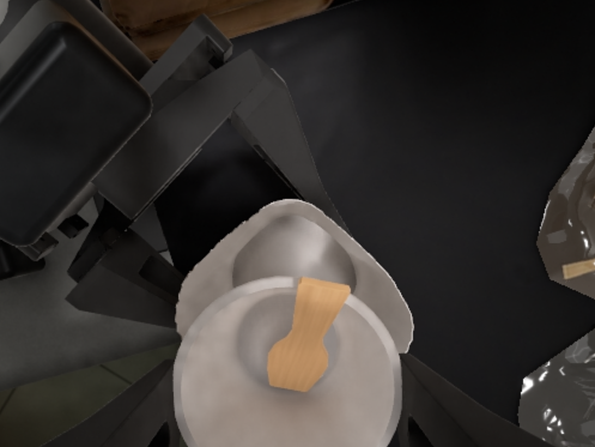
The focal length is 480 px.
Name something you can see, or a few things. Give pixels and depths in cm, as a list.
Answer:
- small wooden utensil (286, 369): 13.4 cm

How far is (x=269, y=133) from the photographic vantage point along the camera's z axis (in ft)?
0.56

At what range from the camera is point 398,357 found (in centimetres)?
10.5

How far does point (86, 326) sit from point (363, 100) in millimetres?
563

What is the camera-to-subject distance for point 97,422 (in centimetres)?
7.5

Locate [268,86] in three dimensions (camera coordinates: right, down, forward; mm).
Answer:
(-10, -45, 165)

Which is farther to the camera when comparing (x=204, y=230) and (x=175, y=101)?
(x=204, y=230)

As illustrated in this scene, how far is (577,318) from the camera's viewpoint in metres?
0.26

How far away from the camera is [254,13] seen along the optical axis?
250 mm

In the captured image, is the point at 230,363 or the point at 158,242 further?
the point at 158,242

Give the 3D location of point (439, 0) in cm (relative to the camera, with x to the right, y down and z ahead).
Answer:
(7.3, -11.2, 25.8)

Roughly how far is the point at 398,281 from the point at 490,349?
6.5cm

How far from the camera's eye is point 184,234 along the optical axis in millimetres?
258

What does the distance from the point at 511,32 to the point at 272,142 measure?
16.3 cm

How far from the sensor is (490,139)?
0.26m

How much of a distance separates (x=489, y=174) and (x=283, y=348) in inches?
7.22

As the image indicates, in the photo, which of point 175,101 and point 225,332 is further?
point 175,101

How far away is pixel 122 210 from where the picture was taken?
6.49 inches
